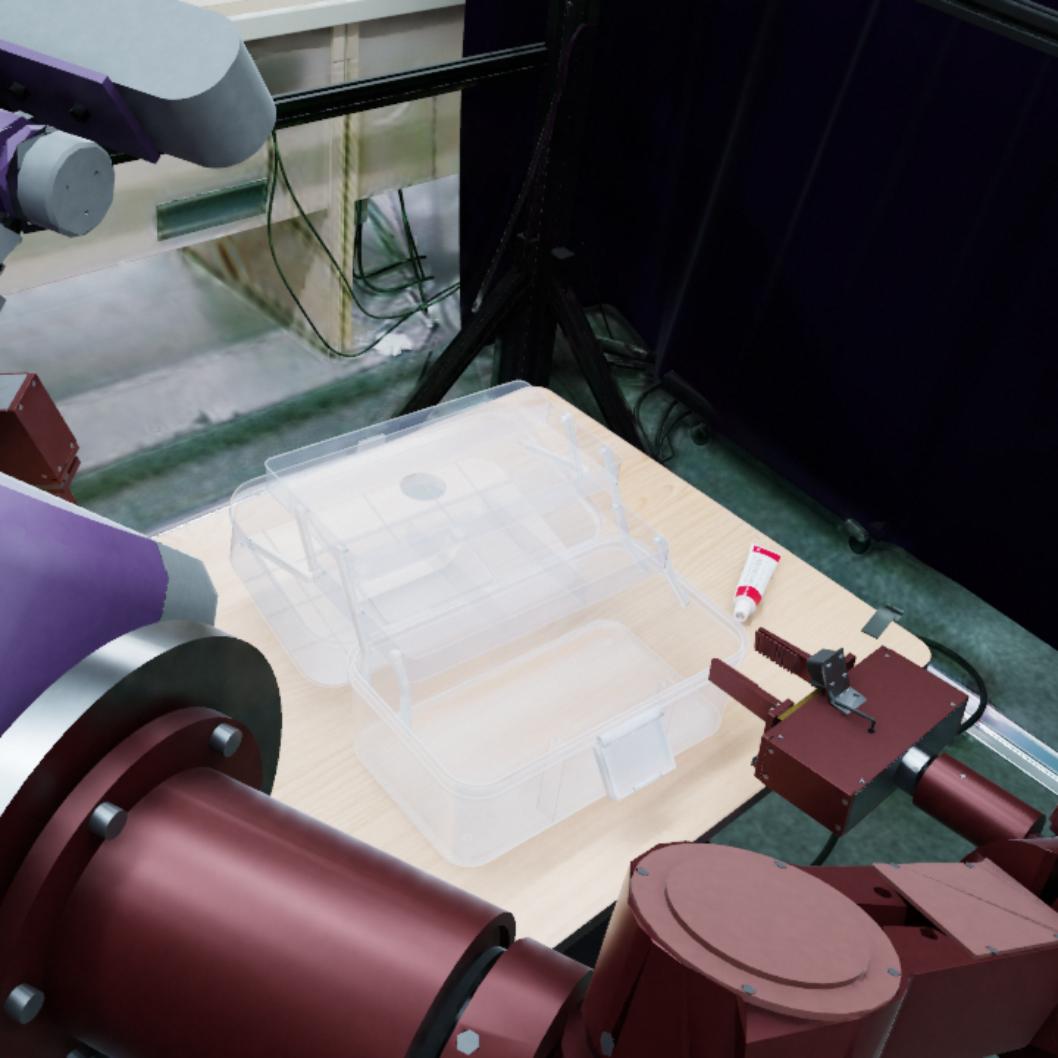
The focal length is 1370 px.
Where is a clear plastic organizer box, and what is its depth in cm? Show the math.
Location: (490, 545)
Opposite edges: (371, 426), (622, 799)
Size in the image = √((622 − 371)² + (799 − 426)²) = 450 px
True size ≈ 40.0 cm
Distance = focal length × true size ÷ size in the image = 1370 × 40.0 ÷ 450 = 121.8 cm
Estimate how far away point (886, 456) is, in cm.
236.3
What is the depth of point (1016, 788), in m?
2.086
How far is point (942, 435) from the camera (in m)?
2.338
